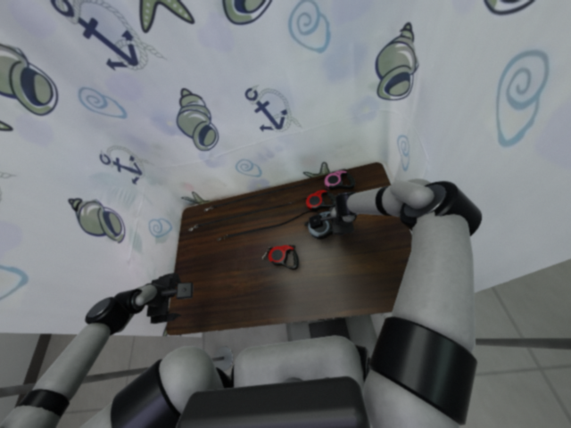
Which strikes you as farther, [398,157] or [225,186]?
[225,186]

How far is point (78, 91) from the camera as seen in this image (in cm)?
65.4

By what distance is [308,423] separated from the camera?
0.192 meters

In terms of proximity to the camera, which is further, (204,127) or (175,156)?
(175,156)

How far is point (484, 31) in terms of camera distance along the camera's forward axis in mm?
397

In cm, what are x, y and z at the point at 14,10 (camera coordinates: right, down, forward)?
(-61.3, -46.1, 47.9)

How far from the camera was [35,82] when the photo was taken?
0.589 meters

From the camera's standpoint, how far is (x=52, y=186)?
1.982 feet

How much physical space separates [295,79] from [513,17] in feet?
1.577

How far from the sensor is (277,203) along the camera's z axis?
1.063 m

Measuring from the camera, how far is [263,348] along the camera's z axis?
36.7 centimetres

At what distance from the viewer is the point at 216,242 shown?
1.040 metres

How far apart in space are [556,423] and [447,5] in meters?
1.696

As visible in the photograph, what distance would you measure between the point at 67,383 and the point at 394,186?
0.653 meters

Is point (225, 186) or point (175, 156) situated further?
point (225, 186)

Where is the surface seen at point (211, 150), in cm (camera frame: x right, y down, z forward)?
(-29.7, -25.4, 89.6)

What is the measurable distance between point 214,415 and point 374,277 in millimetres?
721
